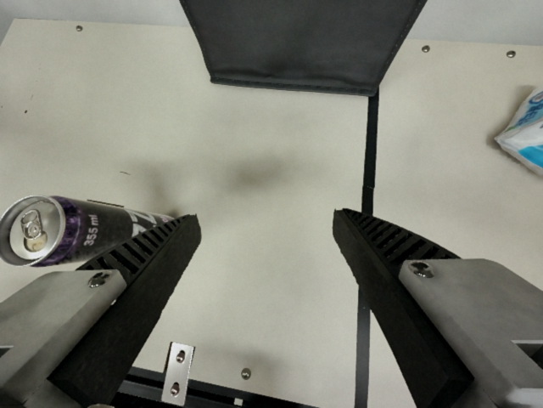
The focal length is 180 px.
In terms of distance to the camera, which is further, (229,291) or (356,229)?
(229,291)

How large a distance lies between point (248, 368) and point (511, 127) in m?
0.526

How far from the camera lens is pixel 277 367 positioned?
0.242 metres

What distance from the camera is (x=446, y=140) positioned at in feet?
0.943

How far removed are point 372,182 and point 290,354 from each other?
278 millimetres

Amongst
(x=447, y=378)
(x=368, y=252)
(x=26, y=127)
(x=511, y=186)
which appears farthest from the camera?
(x=26, y=127)

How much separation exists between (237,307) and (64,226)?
212 millimetres

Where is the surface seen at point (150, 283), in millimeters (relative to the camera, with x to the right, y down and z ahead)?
(-51, 34, 75)

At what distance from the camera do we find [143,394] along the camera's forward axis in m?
0.250

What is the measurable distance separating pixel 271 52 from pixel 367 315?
0.410 m

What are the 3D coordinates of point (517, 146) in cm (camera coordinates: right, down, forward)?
(35.4, -8.2, 25.4)

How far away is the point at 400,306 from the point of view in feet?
0.187

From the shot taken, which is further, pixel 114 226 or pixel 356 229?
pixel 114 226

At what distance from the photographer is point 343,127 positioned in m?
0.302

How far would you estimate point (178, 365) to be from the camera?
251 millimetres

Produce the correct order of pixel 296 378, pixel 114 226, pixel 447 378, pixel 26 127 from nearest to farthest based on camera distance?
pixel 447 378 < pixel 114 226 < pixel 296 378 < pixel 26 127

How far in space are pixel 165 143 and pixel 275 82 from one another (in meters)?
0.225

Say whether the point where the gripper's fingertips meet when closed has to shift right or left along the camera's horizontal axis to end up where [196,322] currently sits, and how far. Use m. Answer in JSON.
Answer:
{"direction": "left", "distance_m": 0.105}

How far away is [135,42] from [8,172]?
34.1cm

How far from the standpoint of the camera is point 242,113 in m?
0.318

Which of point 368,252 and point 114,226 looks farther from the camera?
point 114,226

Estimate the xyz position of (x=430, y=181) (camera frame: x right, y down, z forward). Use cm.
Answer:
(24.8, -3.5, 27.7)

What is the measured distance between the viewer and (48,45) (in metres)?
0.373

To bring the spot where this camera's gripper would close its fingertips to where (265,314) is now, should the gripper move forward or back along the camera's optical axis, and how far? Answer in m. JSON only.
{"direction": "forward", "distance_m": 0.128}

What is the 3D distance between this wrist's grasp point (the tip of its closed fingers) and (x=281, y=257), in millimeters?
157

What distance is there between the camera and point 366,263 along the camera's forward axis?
0.079 m

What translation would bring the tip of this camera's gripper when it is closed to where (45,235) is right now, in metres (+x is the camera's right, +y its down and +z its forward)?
(-0.167, 0.009, 0.007)
